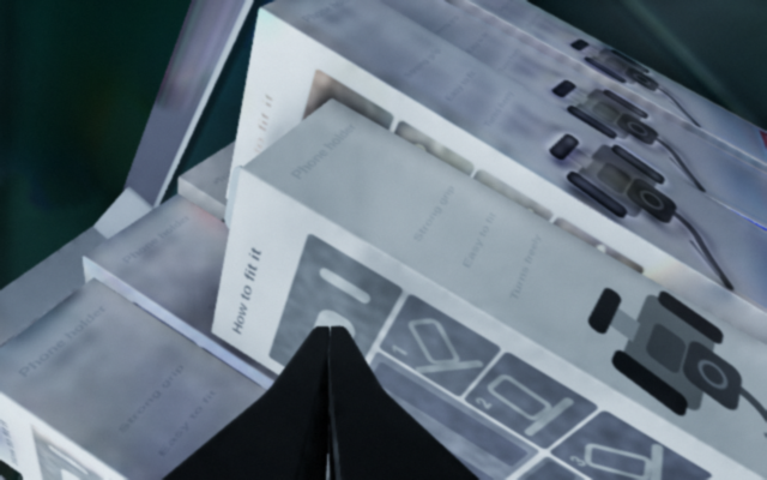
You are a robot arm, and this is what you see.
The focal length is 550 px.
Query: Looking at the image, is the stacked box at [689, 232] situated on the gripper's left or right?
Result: Going by the photo, right.
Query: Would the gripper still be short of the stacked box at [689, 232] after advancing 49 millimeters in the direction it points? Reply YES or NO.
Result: NO
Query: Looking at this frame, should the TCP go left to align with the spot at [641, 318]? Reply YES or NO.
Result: NO
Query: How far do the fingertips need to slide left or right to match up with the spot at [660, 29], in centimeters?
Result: About 12.8 centimeters to the right.
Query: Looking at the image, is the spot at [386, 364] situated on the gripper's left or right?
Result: Right, judging by the image.
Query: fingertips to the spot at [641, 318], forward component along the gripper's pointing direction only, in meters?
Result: About 0.005 meters, forward only.
